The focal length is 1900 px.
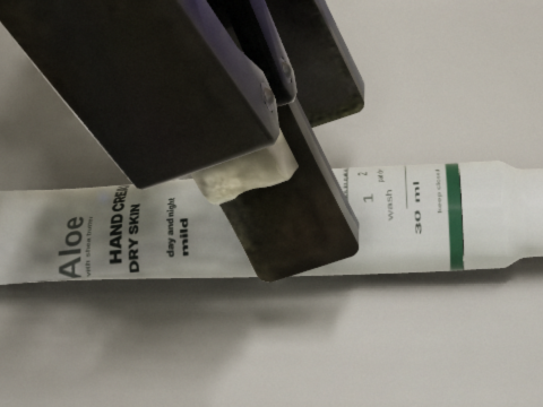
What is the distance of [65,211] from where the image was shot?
15.77 inches

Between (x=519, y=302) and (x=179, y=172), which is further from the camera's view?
(x=519, y=302)

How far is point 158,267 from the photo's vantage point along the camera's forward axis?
39.0cm

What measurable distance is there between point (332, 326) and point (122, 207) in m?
0.050

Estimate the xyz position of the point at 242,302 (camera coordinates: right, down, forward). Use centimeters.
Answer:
(-0.6, 2.1, 39.6)

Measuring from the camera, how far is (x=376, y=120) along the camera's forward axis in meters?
0.450

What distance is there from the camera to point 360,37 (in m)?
0.480

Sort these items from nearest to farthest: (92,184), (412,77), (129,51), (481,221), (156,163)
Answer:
1. (129,51)
2. (156,163)
3. (481,221)
4. (92,184)
5. (412,77)

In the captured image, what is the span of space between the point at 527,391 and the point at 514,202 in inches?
1.56

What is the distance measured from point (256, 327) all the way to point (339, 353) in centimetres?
1.9

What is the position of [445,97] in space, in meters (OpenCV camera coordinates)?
(0.042, -0.025, 0.457)

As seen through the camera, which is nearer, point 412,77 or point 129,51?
point 129,51

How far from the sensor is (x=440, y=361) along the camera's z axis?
0.379 m

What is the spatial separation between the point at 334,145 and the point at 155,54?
14.4 centimetres

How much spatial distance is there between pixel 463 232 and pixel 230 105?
0.090 m

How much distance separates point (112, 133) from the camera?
12.46 inches

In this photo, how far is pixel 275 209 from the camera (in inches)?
14.25

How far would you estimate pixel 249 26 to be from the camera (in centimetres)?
33.5

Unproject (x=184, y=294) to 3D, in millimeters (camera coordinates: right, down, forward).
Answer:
(-18, 19, 399)

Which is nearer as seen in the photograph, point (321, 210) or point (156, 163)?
point (156, 163)

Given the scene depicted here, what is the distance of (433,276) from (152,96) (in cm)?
11.1

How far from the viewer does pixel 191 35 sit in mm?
299

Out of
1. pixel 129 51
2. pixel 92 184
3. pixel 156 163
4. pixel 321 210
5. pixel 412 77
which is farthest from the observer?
pixel 412 77
